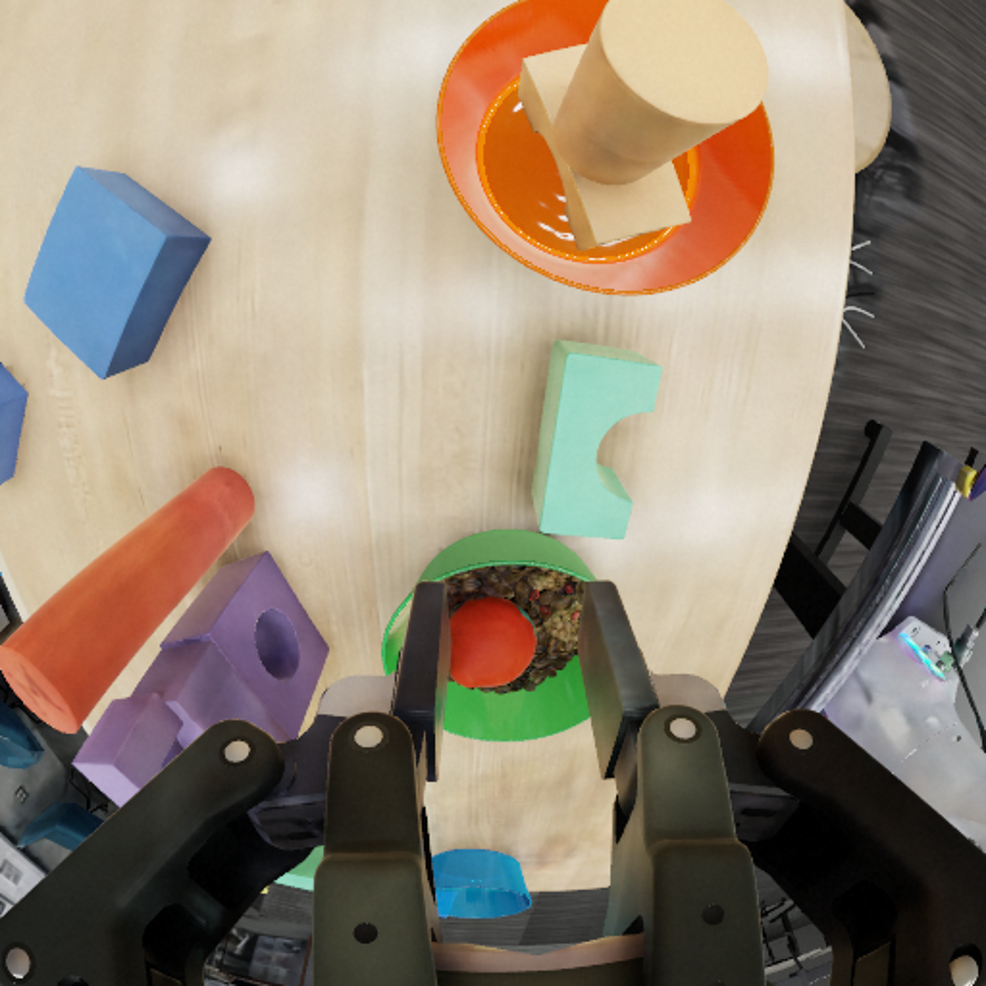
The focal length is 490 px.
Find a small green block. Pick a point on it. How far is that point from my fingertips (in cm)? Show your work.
Where the fingertips would meet: at (514, 616), depth ≈ 10.8 cm
Small green block: at (617, 386), depth ≈ 17.6 cm
Forward = object depth − fingertip depth = 17.6 − 10.8 = 6.8 cm
Right of the fingertips ≈ 4.1 cm
Down from the fingertips ≈ -6.8 cm
Straight-line distance = √(forward² + right² + down²) = √(6.8² + 4.1² + (-6.8)²) = 10.5 cm
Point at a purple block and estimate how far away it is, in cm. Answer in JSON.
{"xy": [278, 671], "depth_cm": 24.3}
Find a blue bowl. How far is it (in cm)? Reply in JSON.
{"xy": [484, 882], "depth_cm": 35.3}
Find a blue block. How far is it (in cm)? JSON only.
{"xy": [128, 262], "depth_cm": 15.0}
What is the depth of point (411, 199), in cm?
17.9
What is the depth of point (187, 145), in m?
0.160
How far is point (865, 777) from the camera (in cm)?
4.7
